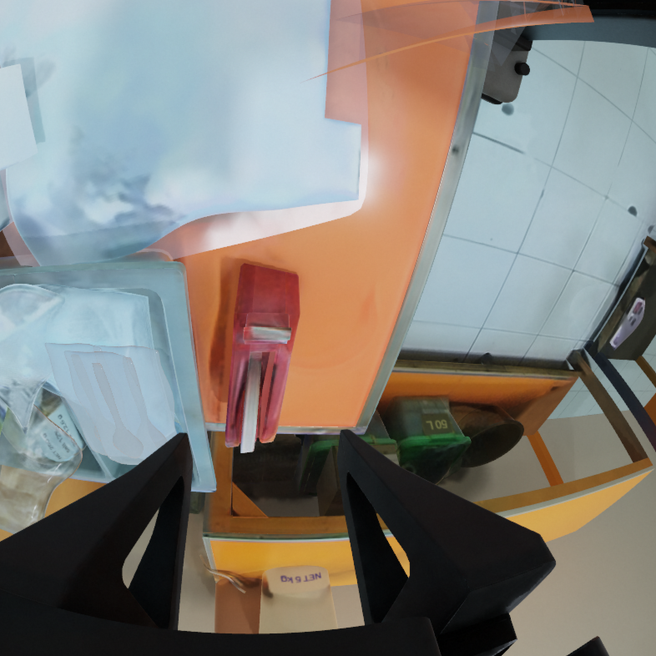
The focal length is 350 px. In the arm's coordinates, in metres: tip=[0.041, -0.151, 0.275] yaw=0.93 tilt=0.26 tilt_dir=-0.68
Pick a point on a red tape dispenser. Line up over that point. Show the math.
Red tape dispenser: pixel (256, 326)
Going straight down, the gripper lands at: (267, 223)
Offset right in the image ≈ -0.007 m
Offset up in the image ≈ -0.051 m
Image right, in the arm's axes = (cos(yaw), sin(yaw)) = (cos(0.93), sin(0.93)) = (0.598, 0.802)
Image up, in the arm's axes = (-sin(yaw), cos(yaw)) = (-0.802, 0.598)
Move = offset right * image right + offset up * image up = -0.007 * (0.598, 0.802) + (-0.051) * (-0.802, 0.598) = (0.037, -0.036) m
New position = tip + move = (0.041, -0.151) + (0.037, -0.036) = (0.078, -0.187) m
Distance to move = sqrt(0.037^2 + (-0.036)^2) = 0.052 m
Lined up already (within 0.02 m)? 0.052 >= 0.02, so no
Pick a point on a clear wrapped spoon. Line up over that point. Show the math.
Clear wrapped spoon: pixel (91, 384)
Going straight down, the gripper lands at: (267, 223)
Offset right in the image ≈ -0.109 m
Offset up in the image ≈ -0.046 m
Image right, in the arm's axes = (cos(yaw), sin(yaw)) = (cos(0.93), sin(0.93)) = (0.598, 0.802)
Image up, in the arm's axes = (-sin(yaw), cos(yaw)) = (-0.802, 0.598)
Move = offset right * image right + offset up * image up = -0.109 * (0.598, 0.802) + (-0.046) * (-0.802, 0.598) = (-0.028, -0.115) m
New position = tip + move = (0.041, -0.151) + (-0.028, -0.115) = (0.013, -0.266) m
Distance to move = sqrt((-0.028)^2 + (-0.115)^2) = 0.118 m
Lined up already (within 0.02 m)? 0.118 >= 0.02, so no
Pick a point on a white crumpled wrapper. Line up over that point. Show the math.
White crumpled wrapper: pixel (12, 359)
Going straight down, the gripper lands at: (267, 223)
Offset right in the image ≈ -0.164 m
Offset up in the image ≈ -0.025 m
Image right, in the arm's axes = (cos(yaw), sin(yaw)) = (cos(0.93), sin(0.93)) = (0.598, 0.802)
Image up, in the arm's axes = (-sin(yaw), cos(yaw)) = (-0.802, 0.598)
Move = offset right * image right + offset up * image up = -0.164 * (0.598, 0.802) + (-0.025) * (-0.802, 0.598) = (-0.078, -0.146) m
New position = tip + move = (0.041, -0.151) + (-0.078, -0.146) = (-0.037, -0.297) m
Distance to move = sqrt((-0.078)^2 + (-0.146)^2) = 0.166 m
Lined up already (within 0.02 m)? 0.166 >= 0.02, so no
